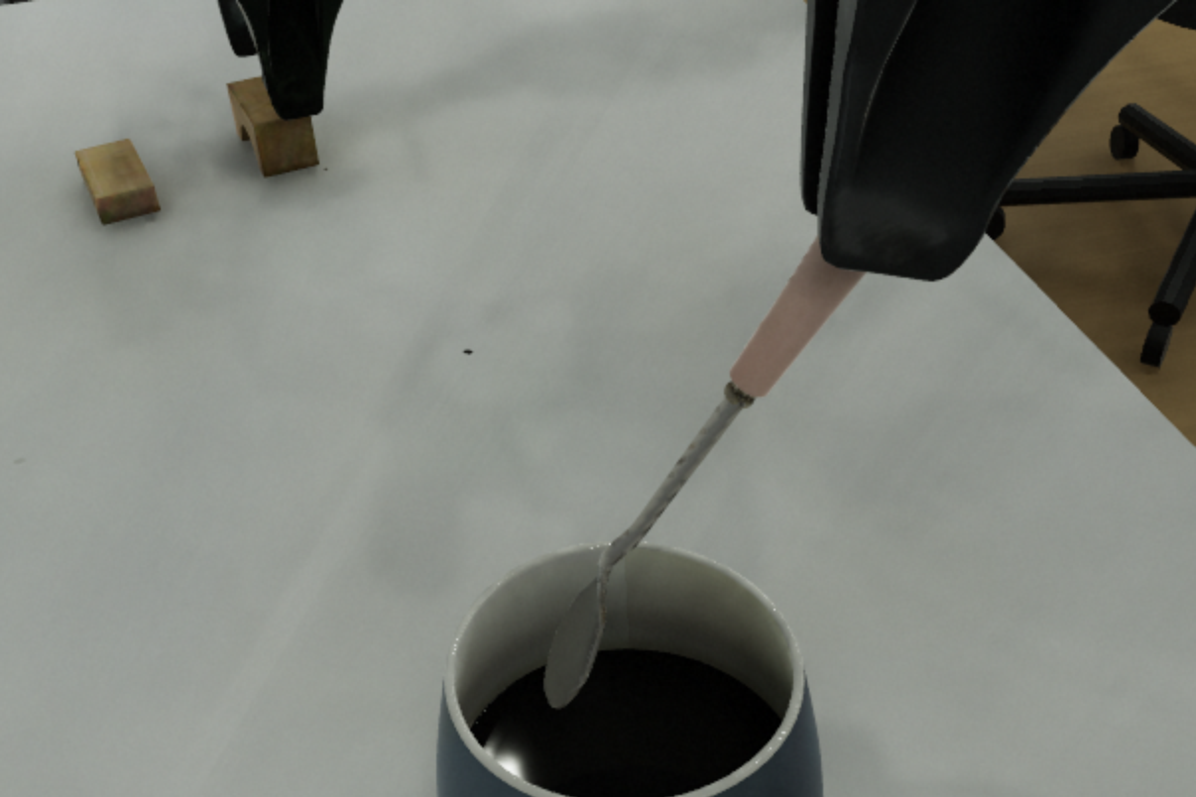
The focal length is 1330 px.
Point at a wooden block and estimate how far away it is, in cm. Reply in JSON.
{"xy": [129, 197], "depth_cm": 65.0}
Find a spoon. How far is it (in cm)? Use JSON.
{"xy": [780, 338], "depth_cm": 23.7}
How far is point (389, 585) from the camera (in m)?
0.44
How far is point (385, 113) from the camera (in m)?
0.73
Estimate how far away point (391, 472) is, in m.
0.49
